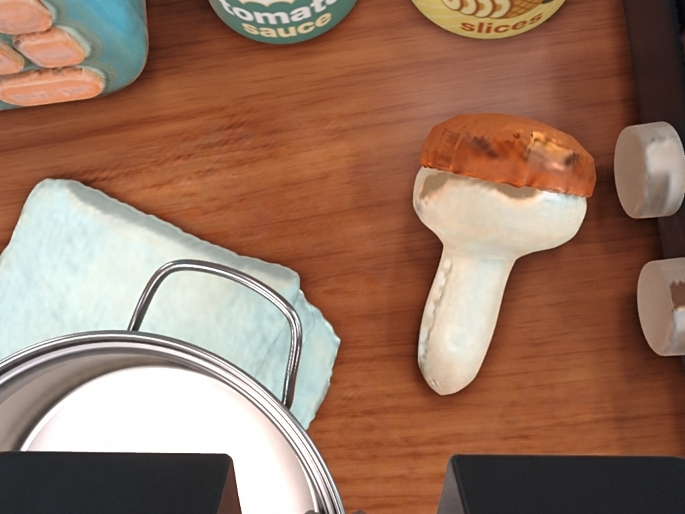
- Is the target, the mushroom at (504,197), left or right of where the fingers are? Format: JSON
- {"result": "right"}
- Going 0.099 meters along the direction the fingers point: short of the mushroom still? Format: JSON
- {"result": false}
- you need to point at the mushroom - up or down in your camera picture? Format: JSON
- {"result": "up"}
